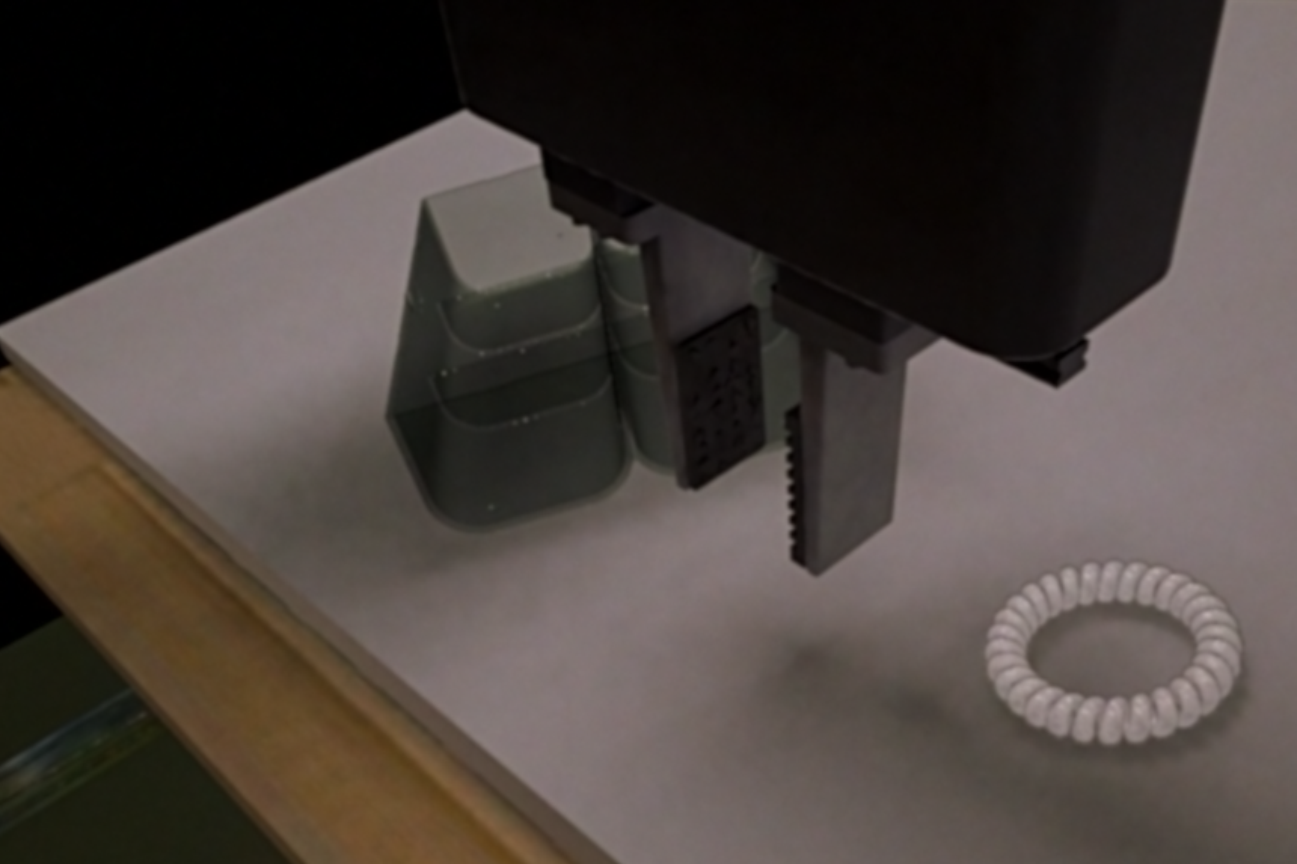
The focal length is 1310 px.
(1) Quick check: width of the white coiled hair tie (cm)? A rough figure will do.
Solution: 5 centimetres
